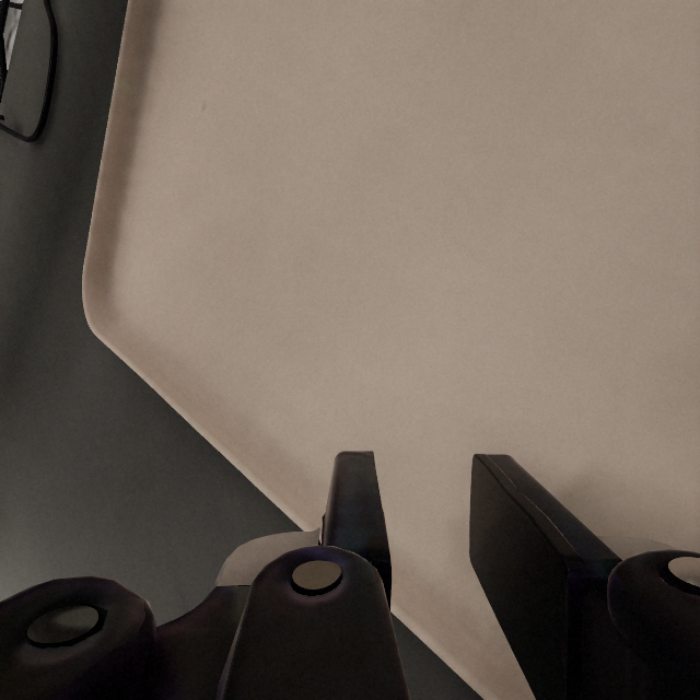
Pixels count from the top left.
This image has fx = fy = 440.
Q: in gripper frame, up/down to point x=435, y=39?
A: 12 centimetres up.
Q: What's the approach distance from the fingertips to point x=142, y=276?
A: About 17 centimetres.
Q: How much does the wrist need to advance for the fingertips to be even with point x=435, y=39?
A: About 7 centimetres.
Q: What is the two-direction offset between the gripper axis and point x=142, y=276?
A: 13 centimetres to the left, 6 centimetres up.
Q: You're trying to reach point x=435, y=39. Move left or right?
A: Right.
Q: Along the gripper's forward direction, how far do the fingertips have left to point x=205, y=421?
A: About 11 centimetres.
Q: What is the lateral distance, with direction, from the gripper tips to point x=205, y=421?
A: 8 centimetres to the left.
